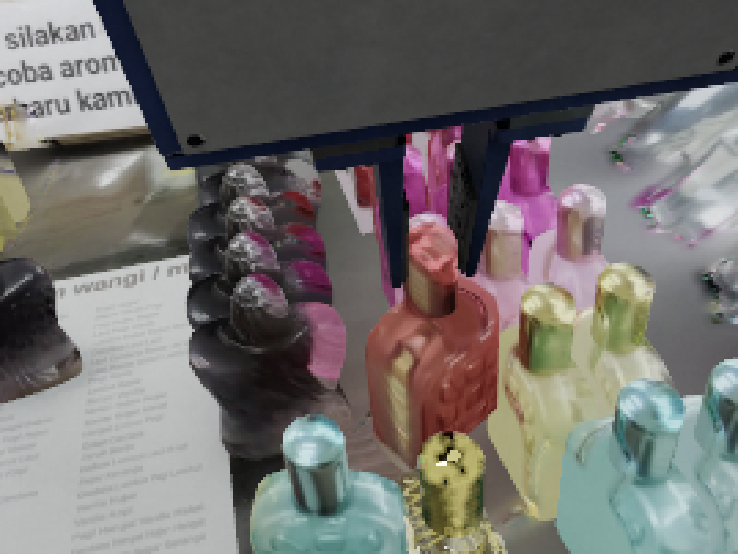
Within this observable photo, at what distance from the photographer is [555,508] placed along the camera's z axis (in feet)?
1.132

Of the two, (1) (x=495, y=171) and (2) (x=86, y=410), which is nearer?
(1) (x=495, y=171)

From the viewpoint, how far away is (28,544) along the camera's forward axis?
360 mm

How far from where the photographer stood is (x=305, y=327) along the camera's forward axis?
34.3 centimetres

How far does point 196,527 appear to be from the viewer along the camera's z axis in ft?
1.184

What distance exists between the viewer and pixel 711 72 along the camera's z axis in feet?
0.642

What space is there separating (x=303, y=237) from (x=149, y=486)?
0.151 m

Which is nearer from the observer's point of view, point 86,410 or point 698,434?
point 698,434

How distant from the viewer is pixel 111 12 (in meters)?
0.148

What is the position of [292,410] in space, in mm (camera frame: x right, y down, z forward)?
(-38, 66, 371)

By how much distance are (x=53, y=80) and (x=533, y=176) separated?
46.6 centimetres

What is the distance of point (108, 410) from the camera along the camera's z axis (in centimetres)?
42.4

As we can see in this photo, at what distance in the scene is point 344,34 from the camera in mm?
163

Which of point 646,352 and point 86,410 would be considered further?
point 86,410

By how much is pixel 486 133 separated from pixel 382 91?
0.049m

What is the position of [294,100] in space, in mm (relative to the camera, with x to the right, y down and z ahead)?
(-18, -42, 179)

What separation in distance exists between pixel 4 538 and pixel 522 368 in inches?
10.41
